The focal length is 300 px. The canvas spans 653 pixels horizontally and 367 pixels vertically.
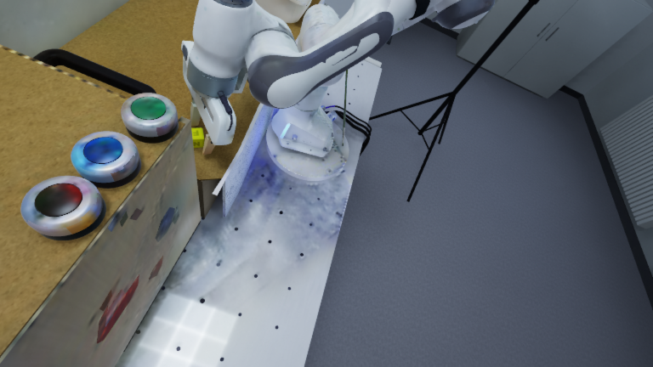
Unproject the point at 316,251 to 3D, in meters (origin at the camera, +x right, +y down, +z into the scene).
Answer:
(-0.029, 0.197, 0.887)

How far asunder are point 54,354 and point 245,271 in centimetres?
43.8

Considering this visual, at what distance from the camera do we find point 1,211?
0.35 m

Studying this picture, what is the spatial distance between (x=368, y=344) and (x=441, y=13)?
5.020 ft

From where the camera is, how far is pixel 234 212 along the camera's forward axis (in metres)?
0.87

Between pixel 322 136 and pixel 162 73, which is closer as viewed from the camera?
pixel 162 73

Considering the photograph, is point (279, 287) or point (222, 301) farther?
point (279, 287)

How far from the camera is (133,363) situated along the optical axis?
2.089 feet

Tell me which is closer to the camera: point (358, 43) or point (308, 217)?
point (358, 43)

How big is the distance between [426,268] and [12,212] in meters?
1.93

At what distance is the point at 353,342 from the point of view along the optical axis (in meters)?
1.56

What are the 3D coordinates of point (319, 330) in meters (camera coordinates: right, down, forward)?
(-0.037, 0.746, 1.545)

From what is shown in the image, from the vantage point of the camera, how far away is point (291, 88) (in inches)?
19.38

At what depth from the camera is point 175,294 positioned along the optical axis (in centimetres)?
72.4

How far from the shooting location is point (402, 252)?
75.87 inches

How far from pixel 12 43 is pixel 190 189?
0.48 meters

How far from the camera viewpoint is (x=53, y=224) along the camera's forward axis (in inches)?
12.89
